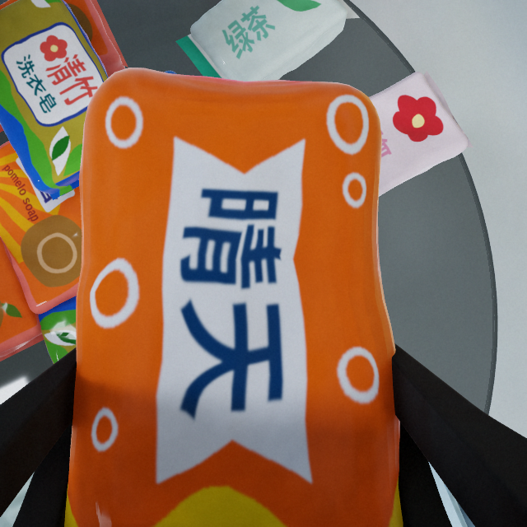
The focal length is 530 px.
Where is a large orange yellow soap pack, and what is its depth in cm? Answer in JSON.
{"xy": [235, 413], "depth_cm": 9.4}
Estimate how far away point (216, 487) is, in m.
0.092
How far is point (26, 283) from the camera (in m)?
0.331
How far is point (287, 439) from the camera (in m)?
0.094
